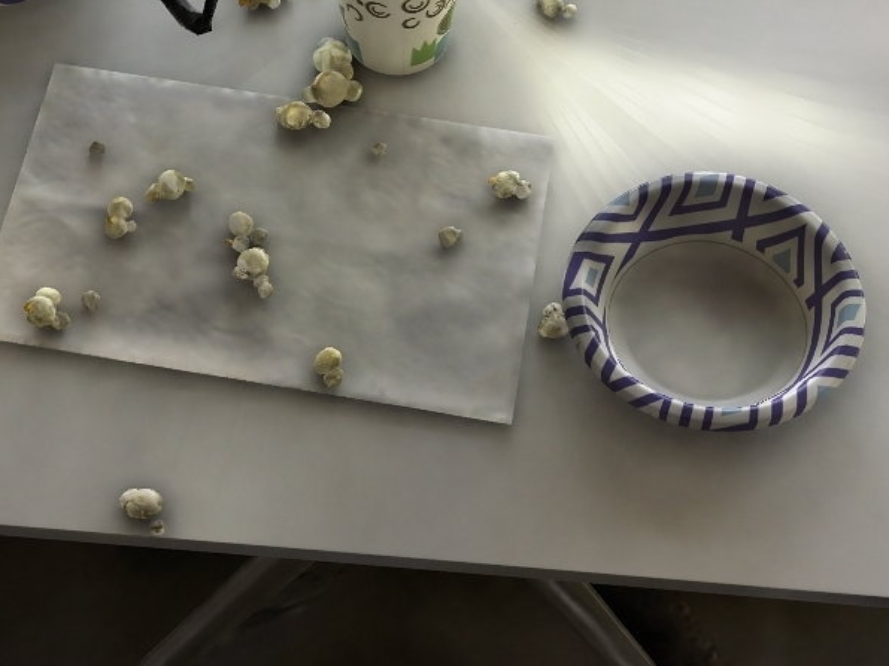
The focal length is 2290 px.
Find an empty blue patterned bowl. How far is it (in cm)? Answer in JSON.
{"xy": [721, 328], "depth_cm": 117.7}
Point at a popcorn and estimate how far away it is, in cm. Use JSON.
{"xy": [325, 94], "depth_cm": 124.0}
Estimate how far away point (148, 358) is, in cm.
116.7
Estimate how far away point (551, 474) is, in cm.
113.5
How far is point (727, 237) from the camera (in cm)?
119.6
